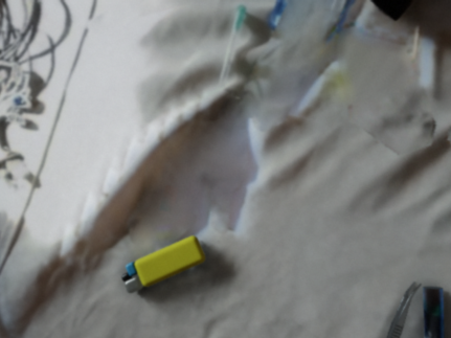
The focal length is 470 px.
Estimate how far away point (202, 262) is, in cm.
34.2
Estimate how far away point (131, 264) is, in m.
0.34
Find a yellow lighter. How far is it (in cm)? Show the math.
Pixel: (172, 260)
Edges: (124, 281), (201, 247)
Size in pixels = √((201 - 124)² + (281 - 247)²) = 84 px
Real size ≈ 6.2 cm
Depth = focal length · real size / size in pixels = 470 · 6.2 / 84 = 34.7 cm
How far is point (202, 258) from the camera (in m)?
0.34
